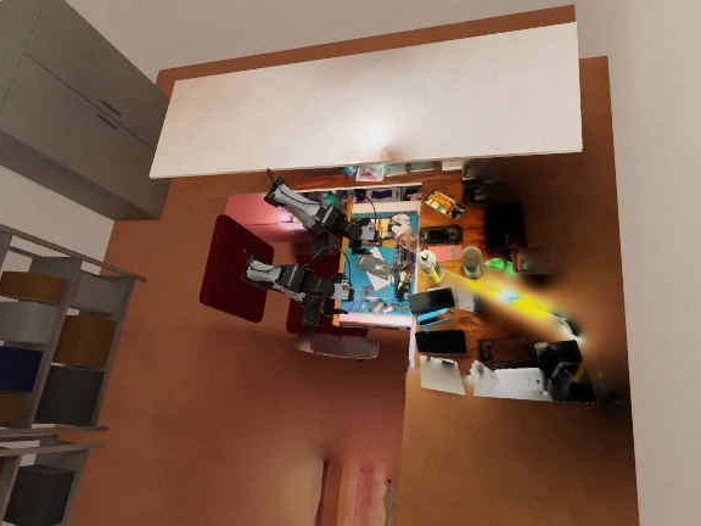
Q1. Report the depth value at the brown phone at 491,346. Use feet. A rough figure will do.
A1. Roughly 5ft.

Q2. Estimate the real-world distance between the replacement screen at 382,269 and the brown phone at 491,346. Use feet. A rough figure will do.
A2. Roughly 2ft.

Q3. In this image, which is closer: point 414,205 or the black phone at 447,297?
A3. The black phone at 447,297.

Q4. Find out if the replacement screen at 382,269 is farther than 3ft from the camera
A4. Yes.

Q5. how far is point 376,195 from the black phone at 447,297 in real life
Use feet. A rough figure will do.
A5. Roughly 3ft.

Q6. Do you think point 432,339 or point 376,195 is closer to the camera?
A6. Point 432,339.

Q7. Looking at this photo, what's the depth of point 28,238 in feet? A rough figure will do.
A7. Roughly 8ft.

